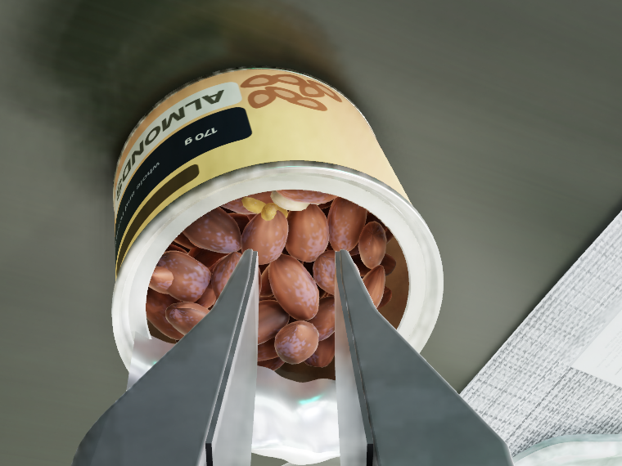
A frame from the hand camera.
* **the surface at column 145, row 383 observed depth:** 15.3 cm
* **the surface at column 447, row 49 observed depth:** 26.9 cm
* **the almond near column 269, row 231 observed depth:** 23.5 cm
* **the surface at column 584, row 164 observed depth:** 30.2 cm
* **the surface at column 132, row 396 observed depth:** 15.0 cm
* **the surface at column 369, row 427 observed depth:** 14.3 cm
